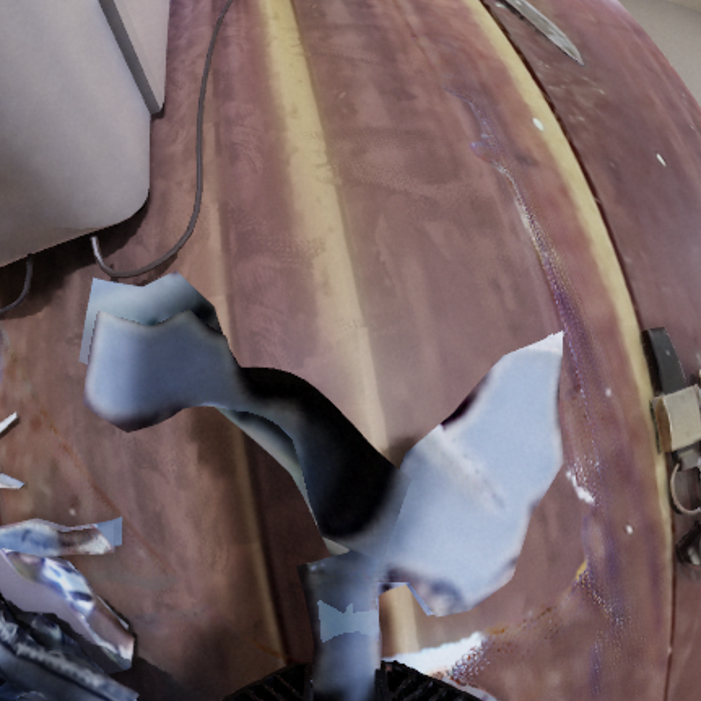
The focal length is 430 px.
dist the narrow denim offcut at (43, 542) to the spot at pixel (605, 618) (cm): 29.4
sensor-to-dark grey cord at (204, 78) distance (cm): 23.0
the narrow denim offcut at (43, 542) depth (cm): 15.7
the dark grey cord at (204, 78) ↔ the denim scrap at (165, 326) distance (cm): 24.0
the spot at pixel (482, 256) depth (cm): 21.3
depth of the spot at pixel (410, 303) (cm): 20.4
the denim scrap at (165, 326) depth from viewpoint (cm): 7.3
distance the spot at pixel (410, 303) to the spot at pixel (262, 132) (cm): 13.1
